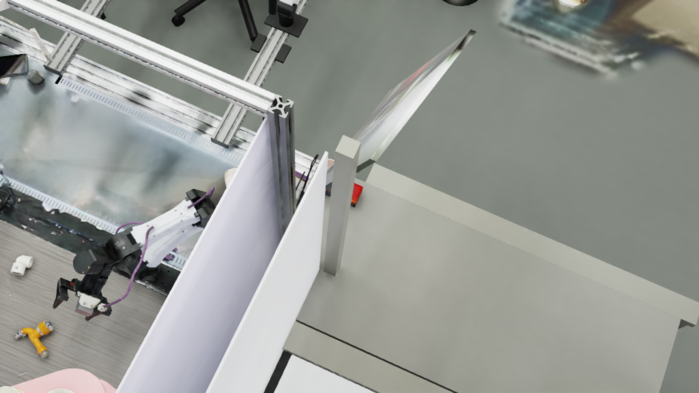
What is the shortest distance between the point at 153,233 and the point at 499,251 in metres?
1.07

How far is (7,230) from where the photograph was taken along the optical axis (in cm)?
248.9

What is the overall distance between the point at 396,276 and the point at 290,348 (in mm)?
394

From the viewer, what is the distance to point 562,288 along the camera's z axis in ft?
8.26

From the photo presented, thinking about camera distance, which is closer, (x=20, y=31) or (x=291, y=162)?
(x=291, y=162)

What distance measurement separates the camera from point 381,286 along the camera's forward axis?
2489mm

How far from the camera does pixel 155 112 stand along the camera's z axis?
8.696 ft

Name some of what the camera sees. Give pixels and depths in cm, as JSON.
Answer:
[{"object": "orange water faucet", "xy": [42, 350], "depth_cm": 234.6}, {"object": "phone", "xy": [11, 65], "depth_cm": 265.5}]

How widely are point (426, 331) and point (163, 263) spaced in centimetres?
82.9

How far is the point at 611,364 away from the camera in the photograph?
2446 mm

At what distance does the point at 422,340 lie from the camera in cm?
243.9

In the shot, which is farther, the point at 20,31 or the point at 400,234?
the point at 20,31

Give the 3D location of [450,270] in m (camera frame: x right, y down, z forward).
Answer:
(0.314, 0.231, 2.518)

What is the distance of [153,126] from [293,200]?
0.77 metres

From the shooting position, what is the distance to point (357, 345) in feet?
7.95

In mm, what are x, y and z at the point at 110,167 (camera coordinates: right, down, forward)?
(-762, -92, 2575)

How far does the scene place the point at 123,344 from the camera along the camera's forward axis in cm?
239.0
